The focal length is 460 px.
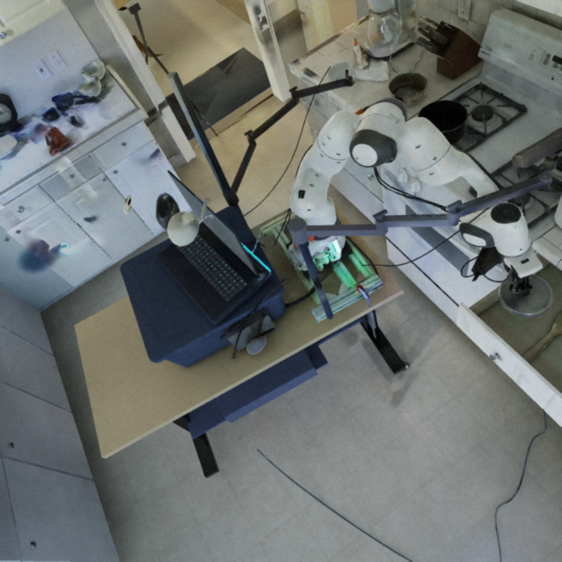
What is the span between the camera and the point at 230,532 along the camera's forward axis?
2165 mm

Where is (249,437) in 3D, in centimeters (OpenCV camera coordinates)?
(-16.4, 80.4, 237.6)

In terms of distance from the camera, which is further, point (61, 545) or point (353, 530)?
point (353, 530)

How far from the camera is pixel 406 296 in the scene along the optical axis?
2.559 metres

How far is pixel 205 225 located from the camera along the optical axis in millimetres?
1735

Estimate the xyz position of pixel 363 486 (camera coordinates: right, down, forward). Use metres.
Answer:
(0.379, 0.944, 2.122)

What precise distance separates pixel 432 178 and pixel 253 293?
68.8 cm

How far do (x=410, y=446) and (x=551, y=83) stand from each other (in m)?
1.617

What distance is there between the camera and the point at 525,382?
4.708 ft

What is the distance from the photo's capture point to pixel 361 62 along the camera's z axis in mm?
2192

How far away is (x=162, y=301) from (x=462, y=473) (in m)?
1.507

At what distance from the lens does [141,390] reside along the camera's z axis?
67.55 inches

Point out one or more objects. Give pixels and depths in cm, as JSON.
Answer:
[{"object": "napkin", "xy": [380, 73], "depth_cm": 216.0}, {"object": "laptop", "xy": [213, 274], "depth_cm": 160.6}]

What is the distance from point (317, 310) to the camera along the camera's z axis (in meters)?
1.658

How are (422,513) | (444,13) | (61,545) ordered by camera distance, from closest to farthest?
(61,545)
(422,513)
(444,13)

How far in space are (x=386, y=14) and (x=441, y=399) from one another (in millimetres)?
1804

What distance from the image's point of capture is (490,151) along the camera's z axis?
178.0 centimetres

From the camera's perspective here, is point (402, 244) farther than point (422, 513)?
Yes
